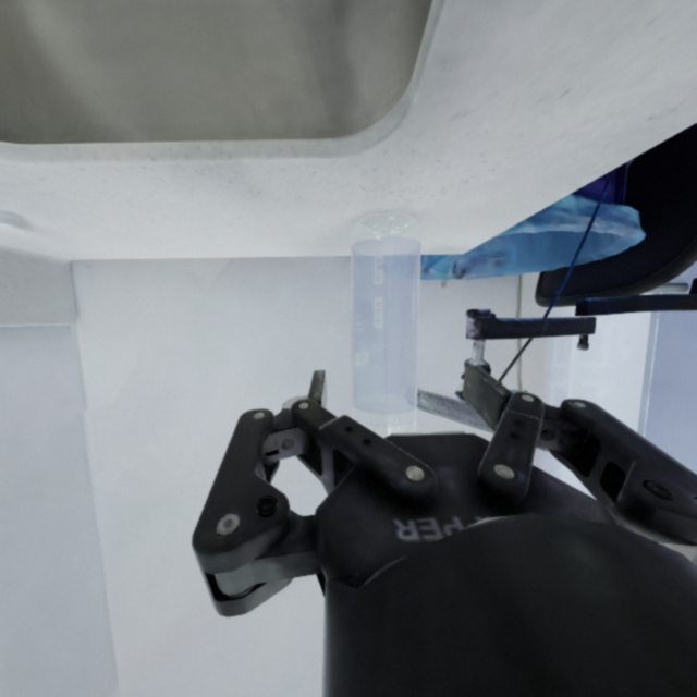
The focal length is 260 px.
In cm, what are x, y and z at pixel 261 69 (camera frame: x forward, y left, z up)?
(16.1, 5.3, 17.1)

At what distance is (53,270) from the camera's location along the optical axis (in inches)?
15.36

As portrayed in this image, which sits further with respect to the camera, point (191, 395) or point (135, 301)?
point (191, 395)

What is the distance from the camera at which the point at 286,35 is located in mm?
159

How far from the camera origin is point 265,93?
0.533ft

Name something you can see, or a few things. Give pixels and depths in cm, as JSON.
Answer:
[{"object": "clear water bottle", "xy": [392, 384], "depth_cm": 25.1}]

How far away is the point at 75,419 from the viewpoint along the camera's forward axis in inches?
16.95

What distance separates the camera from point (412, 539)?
0.06 m

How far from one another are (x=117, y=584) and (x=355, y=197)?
2.505 feet

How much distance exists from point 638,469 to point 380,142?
17.9 cm

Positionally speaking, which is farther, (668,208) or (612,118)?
(668,208)

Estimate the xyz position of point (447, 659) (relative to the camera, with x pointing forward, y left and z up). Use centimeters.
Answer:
(3.2, -1.2, -3.7)

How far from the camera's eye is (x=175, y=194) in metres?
0.20

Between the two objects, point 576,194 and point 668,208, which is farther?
point 668,208

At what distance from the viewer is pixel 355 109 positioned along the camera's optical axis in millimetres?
162

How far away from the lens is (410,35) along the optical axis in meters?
0.14

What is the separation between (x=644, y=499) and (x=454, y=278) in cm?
92.7

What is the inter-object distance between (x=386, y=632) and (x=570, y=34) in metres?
0.17
